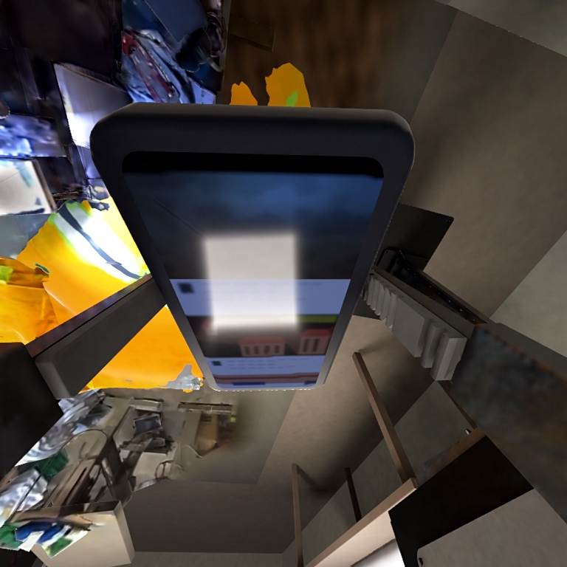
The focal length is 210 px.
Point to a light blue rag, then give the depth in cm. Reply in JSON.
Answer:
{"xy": [167, 52], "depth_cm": 26.6}

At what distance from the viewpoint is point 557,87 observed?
87.3cm

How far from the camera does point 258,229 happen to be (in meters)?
0.064

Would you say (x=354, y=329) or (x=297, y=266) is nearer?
(x=297, y=266)

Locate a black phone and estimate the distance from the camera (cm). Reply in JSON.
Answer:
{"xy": [256, 201], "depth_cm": 5.8}

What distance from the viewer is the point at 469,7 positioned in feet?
2.437

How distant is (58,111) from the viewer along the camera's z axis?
0.230 meters

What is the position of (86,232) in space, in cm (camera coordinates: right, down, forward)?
(-27.8, -7.2, 29.9)

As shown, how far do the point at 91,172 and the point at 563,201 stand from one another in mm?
1902

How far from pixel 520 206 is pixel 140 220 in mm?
1686

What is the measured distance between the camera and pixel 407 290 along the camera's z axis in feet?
0.225

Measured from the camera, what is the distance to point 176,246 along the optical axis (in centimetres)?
6.7

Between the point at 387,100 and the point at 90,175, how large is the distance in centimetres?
109.4

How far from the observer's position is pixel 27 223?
0.295 meters

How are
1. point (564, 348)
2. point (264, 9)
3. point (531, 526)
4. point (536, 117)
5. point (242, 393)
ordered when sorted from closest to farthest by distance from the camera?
1. point (531, 526)
2. point (264, 9)
3. point (536, 117)
4. point (564, 348)
5. point (242, 393)

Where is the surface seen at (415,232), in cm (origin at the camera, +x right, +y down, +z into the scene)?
(49.9, -19.4, 80.5)

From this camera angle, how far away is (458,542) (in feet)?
0.712

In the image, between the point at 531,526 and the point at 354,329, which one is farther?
the point at 354,329

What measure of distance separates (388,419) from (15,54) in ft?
5.195
